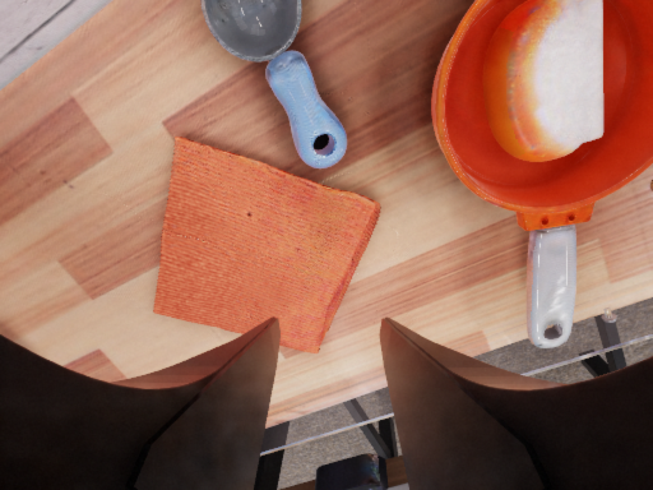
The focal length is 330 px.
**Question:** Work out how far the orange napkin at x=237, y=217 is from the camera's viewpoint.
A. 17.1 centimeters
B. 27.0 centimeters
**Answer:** A

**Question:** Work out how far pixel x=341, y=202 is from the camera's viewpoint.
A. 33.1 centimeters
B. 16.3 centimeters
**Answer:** B

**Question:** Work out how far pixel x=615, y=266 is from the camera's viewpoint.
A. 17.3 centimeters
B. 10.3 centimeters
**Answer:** A

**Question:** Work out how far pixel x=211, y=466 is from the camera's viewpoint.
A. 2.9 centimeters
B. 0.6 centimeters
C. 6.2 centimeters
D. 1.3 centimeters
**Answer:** C

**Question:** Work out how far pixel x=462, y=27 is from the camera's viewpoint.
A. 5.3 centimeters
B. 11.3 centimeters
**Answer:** B

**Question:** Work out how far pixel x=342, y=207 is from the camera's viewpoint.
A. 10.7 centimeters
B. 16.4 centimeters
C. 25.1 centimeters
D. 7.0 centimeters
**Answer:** B

